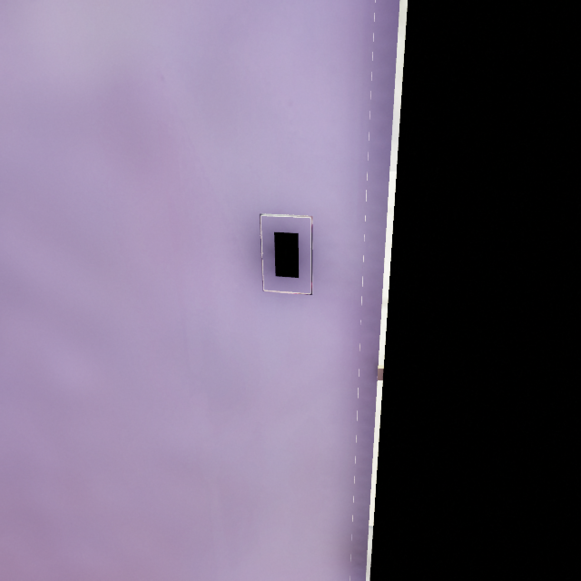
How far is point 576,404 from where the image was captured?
0.67m

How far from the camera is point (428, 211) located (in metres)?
0.62

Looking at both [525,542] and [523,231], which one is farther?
[525,542]

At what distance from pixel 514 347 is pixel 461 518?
32.2cm

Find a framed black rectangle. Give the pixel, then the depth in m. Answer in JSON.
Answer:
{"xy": [284, 269], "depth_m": 0.749}

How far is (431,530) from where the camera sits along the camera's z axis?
2.680ft

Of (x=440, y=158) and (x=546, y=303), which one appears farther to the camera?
(x=546, y=303)

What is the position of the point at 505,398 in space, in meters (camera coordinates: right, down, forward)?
(0.304, 0.153, 0.694)

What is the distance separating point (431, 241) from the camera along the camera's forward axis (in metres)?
0.63

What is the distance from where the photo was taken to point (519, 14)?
0.52 meters

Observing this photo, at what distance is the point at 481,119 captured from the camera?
1.850ft

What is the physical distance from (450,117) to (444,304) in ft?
0.78

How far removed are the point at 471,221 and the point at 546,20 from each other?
223 millimetres

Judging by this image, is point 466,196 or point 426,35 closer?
point 426,35

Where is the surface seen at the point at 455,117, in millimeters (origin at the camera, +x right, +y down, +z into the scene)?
(191, -201, 569)

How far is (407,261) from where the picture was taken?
649 mm

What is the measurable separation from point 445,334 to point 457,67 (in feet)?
1.10

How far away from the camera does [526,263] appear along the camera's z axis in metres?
0.61
